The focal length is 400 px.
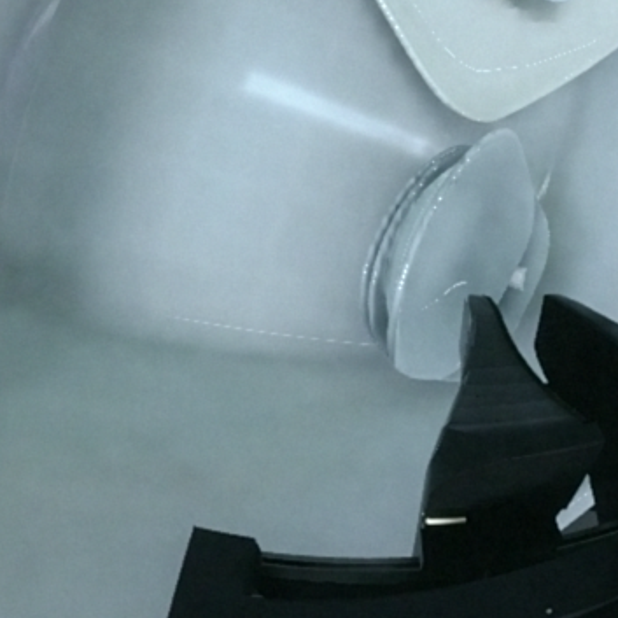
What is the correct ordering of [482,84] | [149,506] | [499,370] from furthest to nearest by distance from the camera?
[482,84]
[149,506]
[499,370]

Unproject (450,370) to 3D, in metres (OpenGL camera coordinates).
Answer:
(0.077, -0.036, -0.215)

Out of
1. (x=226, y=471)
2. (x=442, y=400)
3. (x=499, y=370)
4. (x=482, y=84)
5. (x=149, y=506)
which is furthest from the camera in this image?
(x=442, y=400)

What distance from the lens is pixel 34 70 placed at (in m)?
0.118

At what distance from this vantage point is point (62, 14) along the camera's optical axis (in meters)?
0.112

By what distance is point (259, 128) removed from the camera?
0.543 feet

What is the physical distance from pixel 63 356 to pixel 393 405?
5.84 inches

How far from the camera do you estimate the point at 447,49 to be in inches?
5.79

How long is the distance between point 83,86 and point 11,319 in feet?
0.319

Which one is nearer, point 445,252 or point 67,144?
point 67,144

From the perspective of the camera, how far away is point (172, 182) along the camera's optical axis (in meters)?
0.161

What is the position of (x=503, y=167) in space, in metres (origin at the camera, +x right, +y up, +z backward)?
(0.097, 0.070, -0.177)

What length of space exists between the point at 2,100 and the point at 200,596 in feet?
0.562

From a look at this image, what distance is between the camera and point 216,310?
0.628 feet

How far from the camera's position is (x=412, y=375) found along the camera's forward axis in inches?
7.29

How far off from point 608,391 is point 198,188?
0.165 m

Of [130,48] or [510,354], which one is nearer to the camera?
[510,354]

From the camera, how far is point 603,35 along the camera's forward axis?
175mm

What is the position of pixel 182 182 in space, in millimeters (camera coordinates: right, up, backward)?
(-56, 51, -163)

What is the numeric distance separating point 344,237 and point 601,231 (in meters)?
0.184

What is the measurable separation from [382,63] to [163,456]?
0.195 metres

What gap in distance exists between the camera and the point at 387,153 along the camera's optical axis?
0.637ft

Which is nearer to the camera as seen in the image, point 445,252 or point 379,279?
point 379,279
